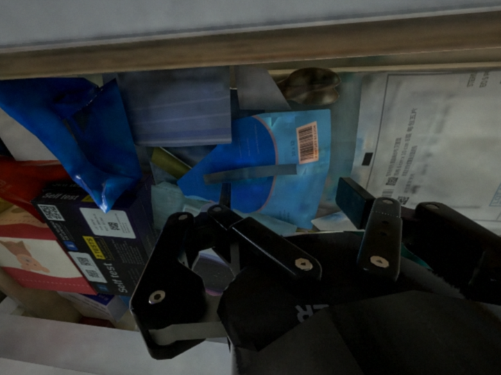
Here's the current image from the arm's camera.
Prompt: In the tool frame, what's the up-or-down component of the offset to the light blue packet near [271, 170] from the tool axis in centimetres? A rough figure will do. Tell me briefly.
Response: Target offset 1 cm up.

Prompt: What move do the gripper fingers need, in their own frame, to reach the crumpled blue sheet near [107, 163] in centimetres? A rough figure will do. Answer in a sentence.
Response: Move 17 cm to the left, 0 cm up and 5 cm forward.

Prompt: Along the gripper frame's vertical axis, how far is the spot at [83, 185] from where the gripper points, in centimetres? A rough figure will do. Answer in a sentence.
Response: The TCP, moving up or down in the gripper's frame to center on the spot at [83, 185], needs to go 1 cm down.

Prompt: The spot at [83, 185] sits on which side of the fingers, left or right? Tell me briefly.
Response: Left, no doubt.

